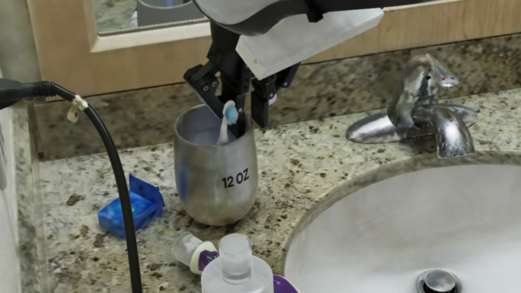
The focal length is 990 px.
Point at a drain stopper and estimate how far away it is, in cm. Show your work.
Position in the image: (443, 280)
Endpoints: (424, 281), (454, 281)
Size in pixels = 454 - 424 = 30 px
Actual size ≈ 3.6 cm
Distance = focal length * actual size / size in pixels = 990 * 3.6 / 30 = 118.8 cm
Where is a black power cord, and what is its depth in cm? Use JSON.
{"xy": [25, 89], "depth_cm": 83.5}
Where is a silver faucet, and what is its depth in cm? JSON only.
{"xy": [401, 116], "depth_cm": 114.5}
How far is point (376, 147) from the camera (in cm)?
114.5
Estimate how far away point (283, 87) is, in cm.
99.5
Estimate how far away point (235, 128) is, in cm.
100.4
